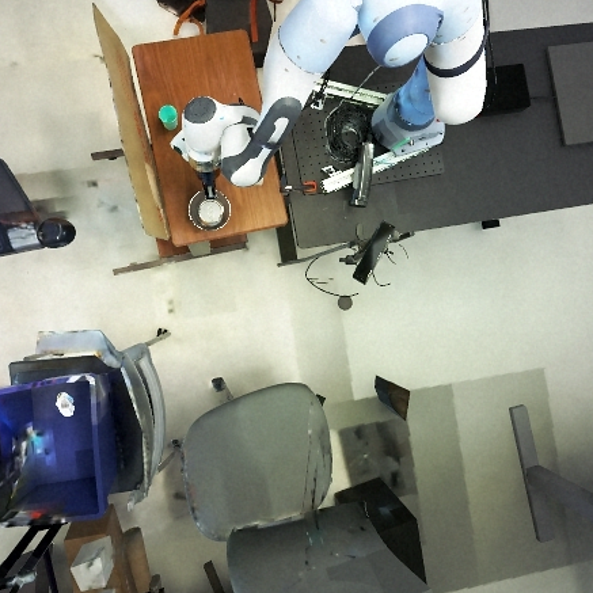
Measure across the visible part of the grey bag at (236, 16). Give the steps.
True span ≈ 35.7 cm
Edge pixels: (198, 1), (271, 30)
Apparent span = √((271 − 198)² + (30 − 1)²) = 79 px
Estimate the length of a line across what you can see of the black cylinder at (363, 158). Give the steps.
True span ≈ 26.4 cm
Edge pixels: (357, 207), (369, 122)
Apparent span = √((369 − 357)² + (207 − 122)²) = 86 px
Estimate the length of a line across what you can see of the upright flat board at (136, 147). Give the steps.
True span ≈ 61.0 cm
Edge pixels: (106, 20), (158, 238)
Apparent span = √((158 − 106)² + (238 − 20)²) = 224 px
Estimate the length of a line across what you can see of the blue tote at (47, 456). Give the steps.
True span ≈ 43.4 cm
Edge pixels: (41, 380), (53, 523)
Apparent span = √((53 − 41)² + (523 − 380)²) = 144 px
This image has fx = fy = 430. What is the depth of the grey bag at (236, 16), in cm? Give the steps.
Depth = focal length × true span ÷ apparent span = 430 × 35.7 ÷ 79 = 194.3 cm
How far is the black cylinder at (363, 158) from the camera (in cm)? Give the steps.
Depth = focal length × true span ÷ apparent span = 430 × 26.4 ÷ 86 = 132.0 cm
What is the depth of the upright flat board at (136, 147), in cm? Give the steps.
Depth = focal length × true span ÷ apparent span = 430 × 61.0 ÷ 224 = 117.1 cm
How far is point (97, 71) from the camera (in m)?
2.037
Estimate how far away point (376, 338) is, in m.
2.145
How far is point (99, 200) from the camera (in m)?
2.022
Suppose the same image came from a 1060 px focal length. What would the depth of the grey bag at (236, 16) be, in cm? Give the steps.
Depth = focal length × true span ÷ apparent span = 1060 × 35.7 ÷ 79 = 479.0 cm
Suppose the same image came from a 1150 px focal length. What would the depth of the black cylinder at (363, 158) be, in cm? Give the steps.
Depth = focal length × true span ÷ apparent span = 1150 × 26.4 ÷ 86 = 353.0 cm
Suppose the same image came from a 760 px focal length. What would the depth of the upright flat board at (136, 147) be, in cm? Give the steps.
Depth = focal length × true span ÷ apparent span = 760 × 61.0 ÷ 224 = 207.0 cm
